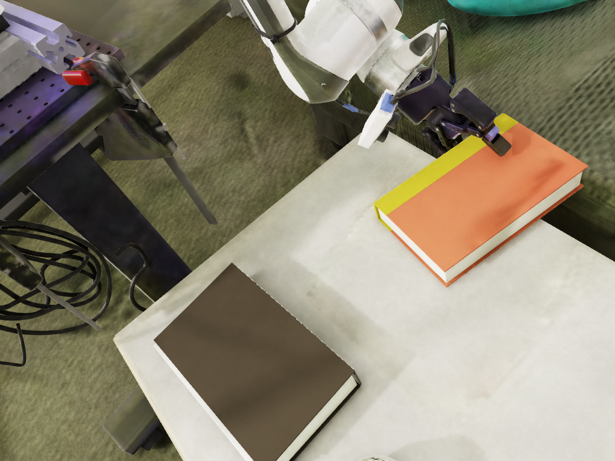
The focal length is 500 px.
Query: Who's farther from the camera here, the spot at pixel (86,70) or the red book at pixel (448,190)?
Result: the red book at pixel (448,190)
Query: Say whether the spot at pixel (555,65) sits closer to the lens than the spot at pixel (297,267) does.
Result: no
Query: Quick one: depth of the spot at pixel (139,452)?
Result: 1.108 m
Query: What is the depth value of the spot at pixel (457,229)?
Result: 0.649 m
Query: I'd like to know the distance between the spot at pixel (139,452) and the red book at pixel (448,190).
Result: 0.898 m
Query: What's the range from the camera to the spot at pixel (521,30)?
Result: 0.909 m
